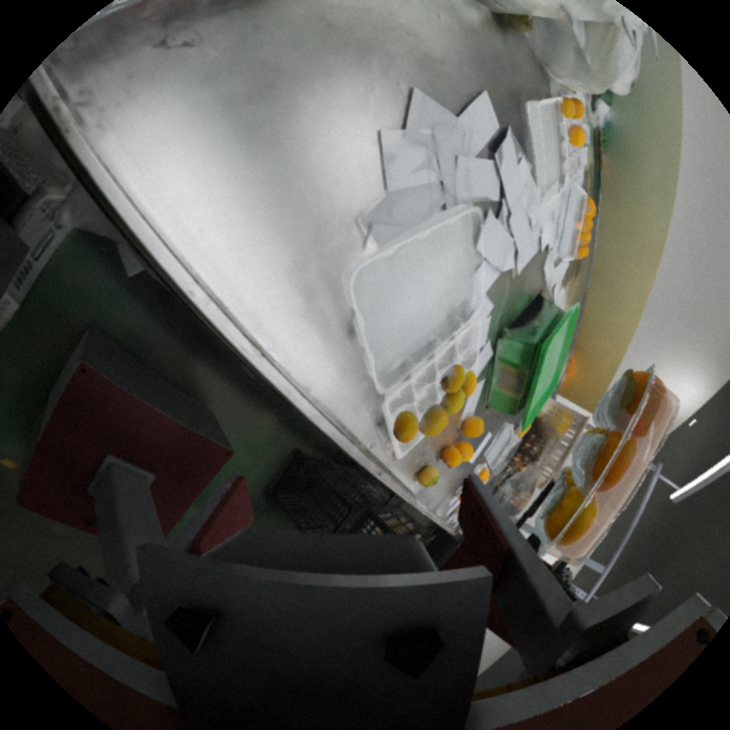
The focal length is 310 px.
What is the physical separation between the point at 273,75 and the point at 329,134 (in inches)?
2.74

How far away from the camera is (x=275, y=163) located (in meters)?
0.183

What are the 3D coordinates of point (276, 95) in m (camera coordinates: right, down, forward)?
(-0.064, -0.195, 0.153)

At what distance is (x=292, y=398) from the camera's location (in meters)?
0.275

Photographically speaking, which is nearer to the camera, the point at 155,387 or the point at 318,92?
the point at 318,92

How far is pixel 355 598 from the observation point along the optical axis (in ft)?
0.052

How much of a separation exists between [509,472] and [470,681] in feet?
5.400

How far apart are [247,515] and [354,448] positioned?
28.2cm

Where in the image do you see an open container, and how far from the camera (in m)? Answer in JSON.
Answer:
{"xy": [553, 130], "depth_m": 0.408}

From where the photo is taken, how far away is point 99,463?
0.595 metres

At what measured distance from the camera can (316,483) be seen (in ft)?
5.905

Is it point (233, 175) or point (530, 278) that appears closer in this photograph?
point (233, 175)

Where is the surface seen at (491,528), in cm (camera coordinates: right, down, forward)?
(3.8, 5.0, 7.8)

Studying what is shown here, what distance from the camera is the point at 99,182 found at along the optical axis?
0.101 metres

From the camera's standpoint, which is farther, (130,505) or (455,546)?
(130,505)

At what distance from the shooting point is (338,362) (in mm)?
322

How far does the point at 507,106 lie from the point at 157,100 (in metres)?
0.453

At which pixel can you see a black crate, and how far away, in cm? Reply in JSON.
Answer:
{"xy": [317, 480], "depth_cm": 180.4}

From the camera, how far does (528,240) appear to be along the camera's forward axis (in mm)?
489
